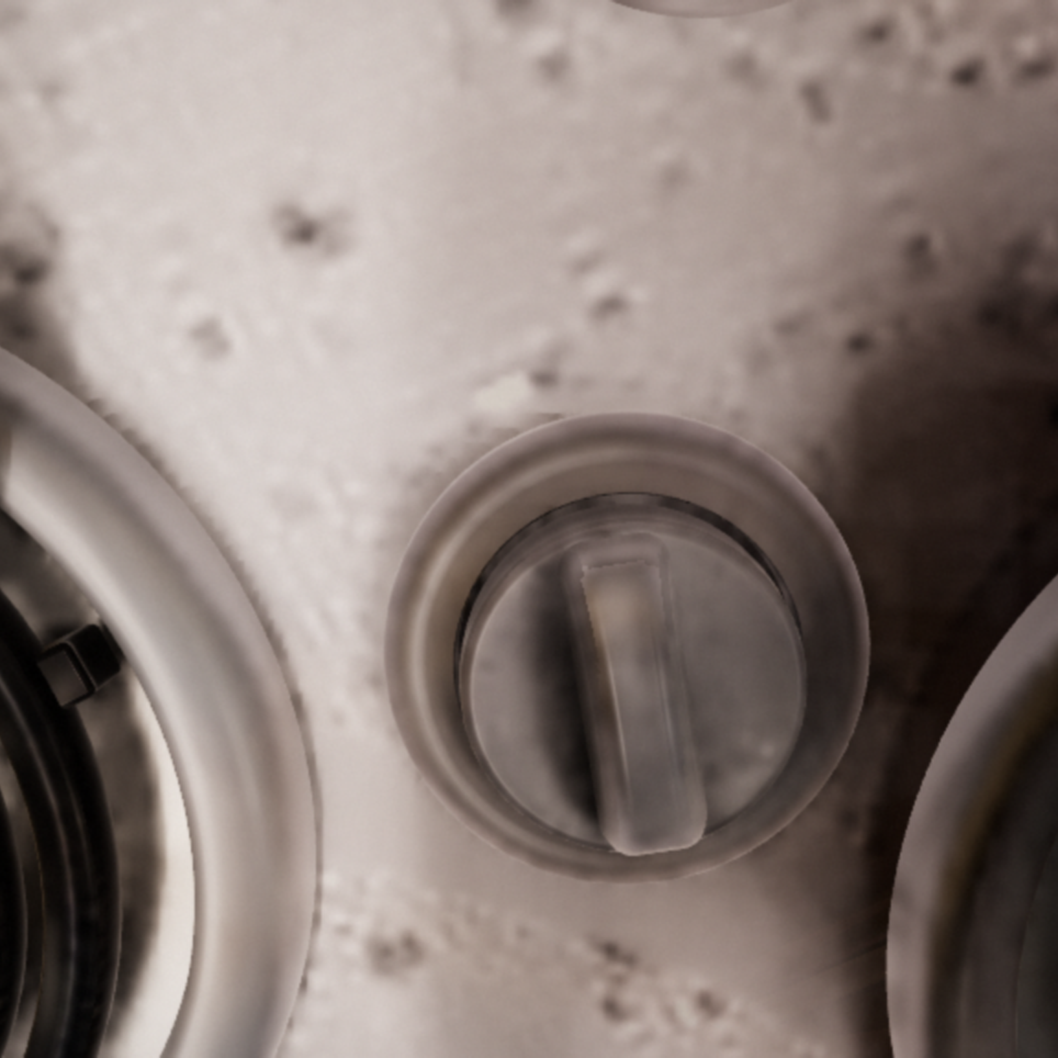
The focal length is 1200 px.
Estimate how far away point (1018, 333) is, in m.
0.129
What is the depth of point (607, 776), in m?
0.118
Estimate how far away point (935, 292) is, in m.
0.129
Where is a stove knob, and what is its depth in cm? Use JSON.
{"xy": [641, 748], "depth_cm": 11.5}
